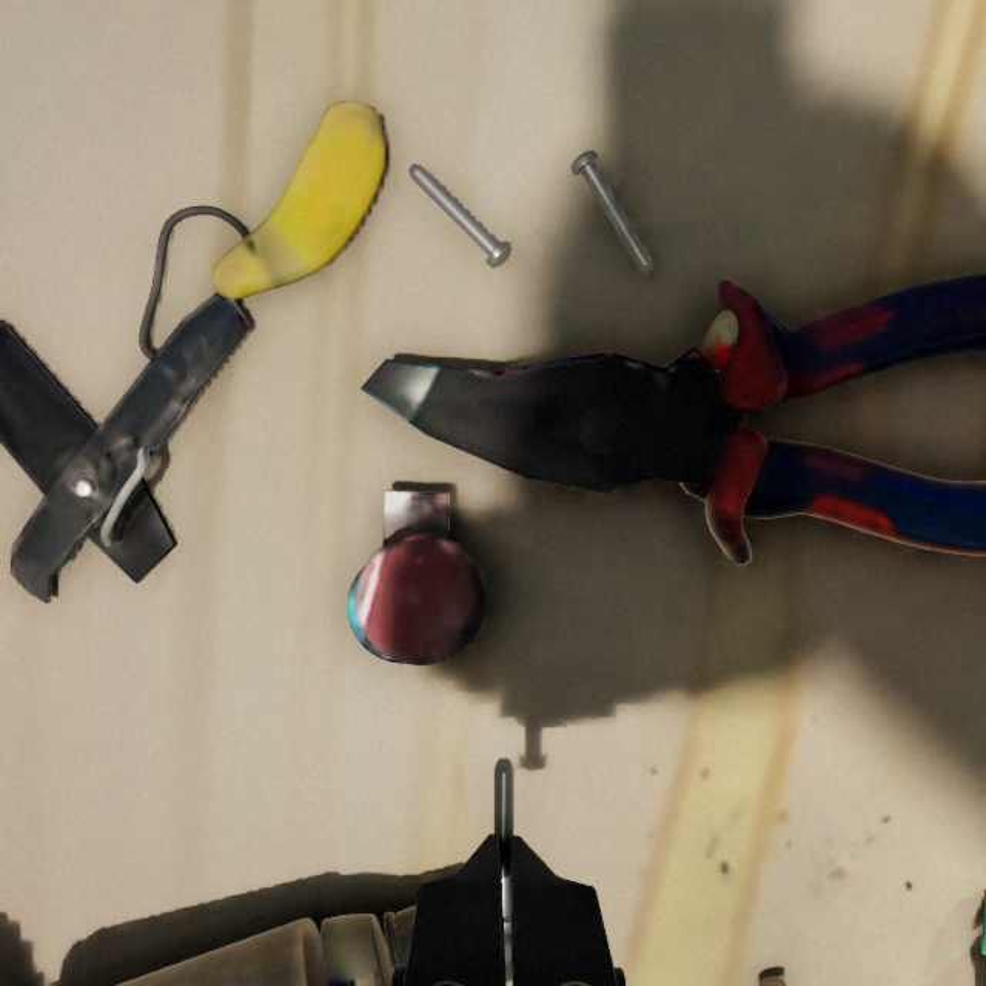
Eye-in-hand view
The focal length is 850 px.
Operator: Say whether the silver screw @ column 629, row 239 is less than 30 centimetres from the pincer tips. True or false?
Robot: True
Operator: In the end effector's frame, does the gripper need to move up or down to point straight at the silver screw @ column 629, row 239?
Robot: Up
